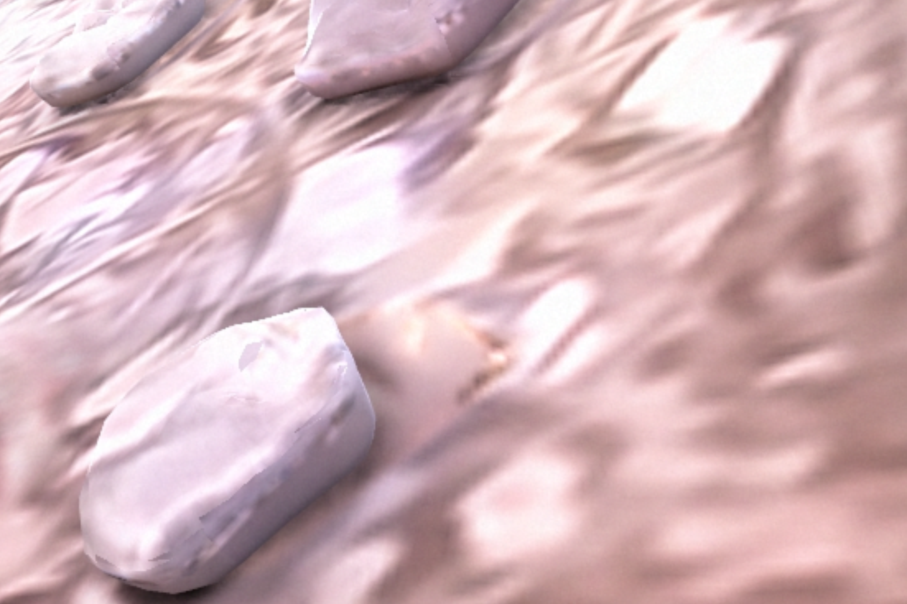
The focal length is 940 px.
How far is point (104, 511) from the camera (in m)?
0.166
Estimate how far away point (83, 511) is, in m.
0.169
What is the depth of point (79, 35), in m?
0.383
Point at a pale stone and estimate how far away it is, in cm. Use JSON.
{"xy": [163, 527], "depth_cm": 15.7}
